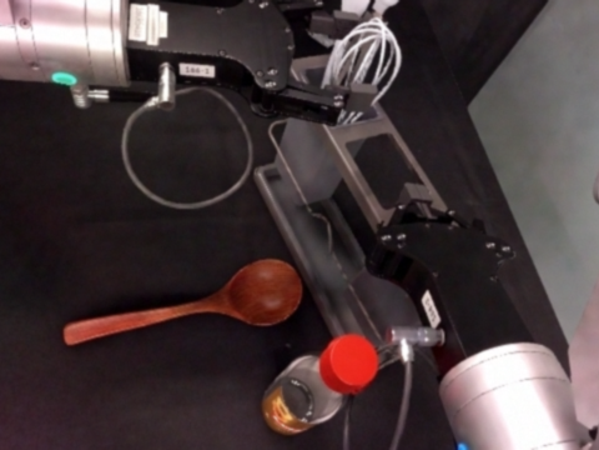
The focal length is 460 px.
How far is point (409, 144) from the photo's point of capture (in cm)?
58.5

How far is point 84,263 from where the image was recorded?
0.41 meters

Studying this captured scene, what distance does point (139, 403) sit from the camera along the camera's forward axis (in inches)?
14.46

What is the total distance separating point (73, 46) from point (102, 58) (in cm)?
1.5

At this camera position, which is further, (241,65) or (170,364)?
(170,364)

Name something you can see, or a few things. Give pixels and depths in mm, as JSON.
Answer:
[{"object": "bottle", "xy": [333, 379], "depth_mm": 249}, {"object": "utensil holder", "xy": [335, 145], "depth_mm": 336}, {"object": "whisk", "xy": [383, 33], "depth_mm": 282}, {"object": "wooden spoon", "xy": [257, 285], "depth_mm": 435}]

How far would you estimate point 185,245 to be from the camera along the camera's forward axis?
441 mm

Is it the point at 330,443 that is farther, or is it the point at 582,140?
the point at 582,140

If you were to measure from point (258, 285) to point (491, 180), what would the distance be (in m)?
0.35

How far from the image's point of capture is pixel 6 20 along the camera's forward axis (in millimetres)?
235

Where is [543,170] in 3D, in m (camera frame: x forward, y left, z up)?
(0.868, -0.477, 0.106)

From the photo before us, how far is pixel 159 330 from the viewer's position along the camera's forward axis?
1.305 ft

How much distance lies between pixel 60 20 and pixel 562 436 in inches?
11.71

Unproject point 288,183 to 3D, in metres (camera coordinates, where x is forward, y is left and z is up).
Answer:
(0.442, 0.010, 0.040)

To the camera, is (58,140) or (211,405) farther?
(58,140)

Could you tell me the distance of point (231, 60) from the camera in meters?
0.27

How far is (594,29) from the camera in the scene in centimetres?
74.9

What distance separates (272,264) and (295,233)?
52mm
